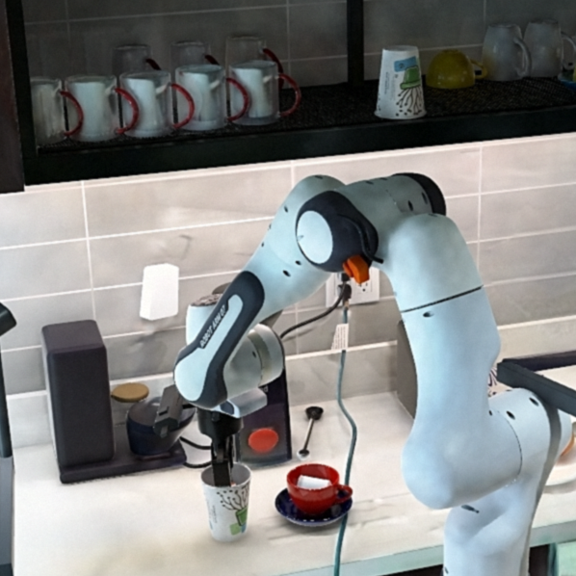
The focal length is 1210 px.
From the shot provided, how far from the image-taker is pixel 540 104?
213.2 cm

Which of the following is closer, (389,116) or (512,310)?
(389,116)

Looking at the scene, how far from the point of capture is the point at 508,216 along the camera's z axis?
254.2 cm

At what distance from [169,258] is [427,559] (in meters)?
0.77

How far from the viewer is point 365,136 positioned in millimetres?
2035

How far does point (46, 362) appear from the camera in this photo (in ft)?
7.21

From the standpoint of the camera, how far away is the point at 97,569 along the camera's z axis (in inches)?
78.46

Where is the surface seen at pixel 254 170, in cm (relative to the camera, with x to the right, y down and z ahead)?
(-6.5, -22.8, 235.6)

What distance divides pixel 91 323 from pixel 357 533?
647 millimetres

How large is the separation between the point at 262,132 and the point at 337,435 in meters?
0.69

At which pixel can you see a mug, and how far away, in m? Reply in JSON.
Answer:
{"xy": [157, 91], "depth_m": 1.956}

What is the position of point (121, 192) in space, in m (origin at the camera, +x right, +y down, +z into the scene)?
(-0.314, -0.181, 2.299)

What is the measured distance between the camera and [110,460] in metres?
2.29

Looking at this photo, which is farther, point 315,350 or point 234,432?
point 315,350

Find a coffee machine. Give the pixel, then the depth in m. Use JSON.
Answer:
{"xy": [78, 341], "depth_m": 2.222}

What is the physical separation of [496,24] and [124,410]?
1.06 metres

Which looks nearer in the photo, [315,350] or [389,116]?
[389,116]

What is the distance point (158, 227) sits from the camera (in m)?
2.34

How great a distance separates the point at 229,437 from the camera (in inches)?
79.65
